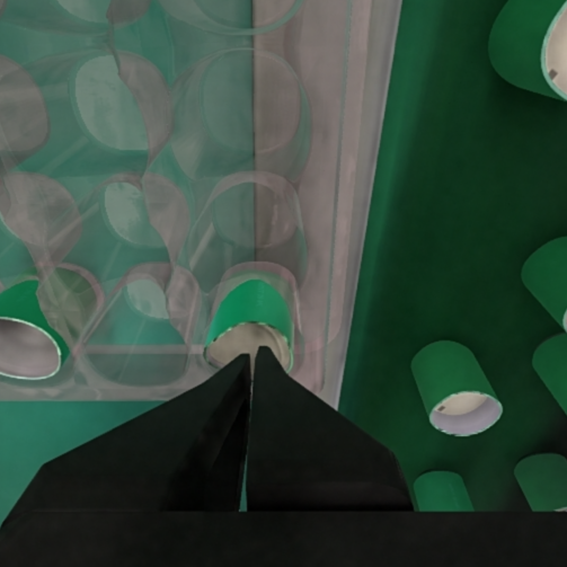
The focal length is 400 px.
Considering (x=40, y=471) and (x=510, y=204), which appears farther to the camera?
(x=510, y=204)

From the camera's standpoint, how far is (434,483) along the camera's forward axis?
246 mm

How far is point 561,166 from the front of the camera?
150 millimetres

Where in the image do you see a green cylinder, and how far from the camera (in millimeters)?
[450,388], 170 millimeters

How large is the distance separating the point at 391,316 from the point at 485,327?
0.047 meters

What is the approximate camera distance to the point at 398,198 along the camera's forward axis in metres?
0.157

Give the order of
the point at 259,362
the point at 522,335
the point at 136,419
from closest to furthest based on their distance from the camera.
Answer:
the point at 136,419
the point at 259,362
the point at 522,335

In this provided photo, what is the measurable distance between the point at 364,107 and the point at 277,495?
11.6 centimetres

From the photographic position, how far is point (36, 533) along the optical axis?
0.045 meters

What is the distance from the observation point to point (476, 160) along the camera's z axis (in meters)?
0.149

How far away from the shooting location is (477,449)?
24.7 cm

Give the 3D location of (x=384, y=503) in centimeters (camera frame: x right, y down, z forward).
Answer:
(1.2, 2.6, 4.8)

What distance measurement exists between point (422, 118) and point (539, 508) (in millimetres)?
225

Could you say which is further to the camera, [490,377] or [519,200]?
[490,377]

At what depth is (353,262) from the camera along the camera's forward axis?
158mm

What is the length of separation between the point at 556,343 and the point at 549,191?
0.247 feet

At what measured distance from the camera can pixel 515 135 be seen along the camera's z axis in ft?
0.472

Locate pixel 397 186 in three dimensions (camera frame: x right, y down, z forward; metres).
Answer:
(0.044, -0.037, 0.155)
